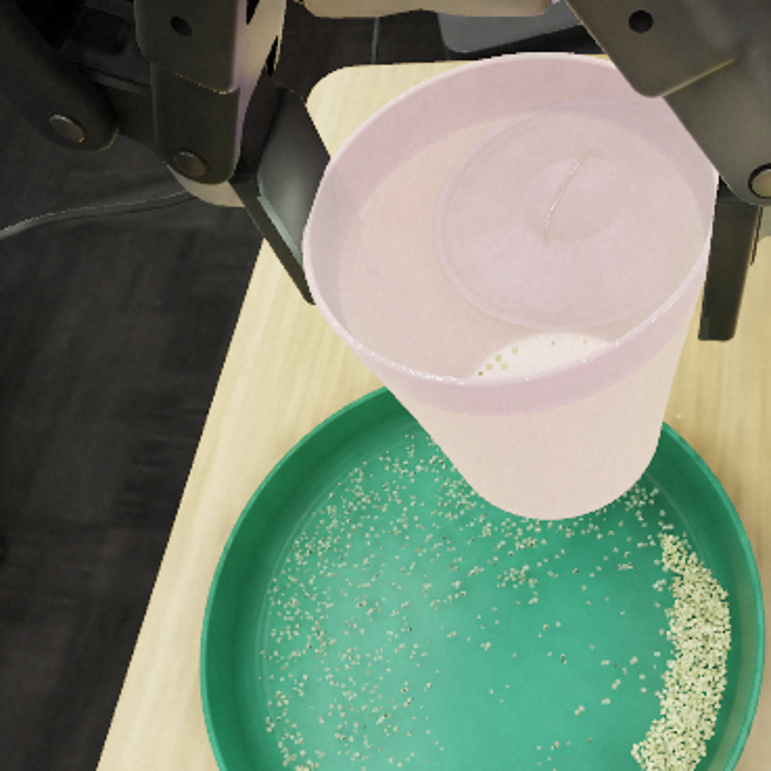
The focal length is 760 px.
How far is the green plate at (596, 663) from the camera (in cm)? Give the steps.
True size: about 18.5 cm
Edge pixels: (201, 636), (758, 703)
Apparent size = sqrt((758 - 201)^2 + (703 - 636)^2) = 561 px
Distance from the camera = focal length * true size / apparent size = 760 * 18.5 / 561 = 25.1 cm
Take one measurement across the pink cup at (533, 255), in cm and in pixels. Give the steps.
True size: about 8.2 cm
Edge pixels: (395, 98), (666, 406)
Apparent size = sqrt((666 - 395)^2 + (406 - 98)^2) = 410 px
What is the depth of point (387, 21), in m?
1.589
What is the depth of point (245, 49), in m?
0.099
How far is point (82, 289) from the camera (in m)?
1.469
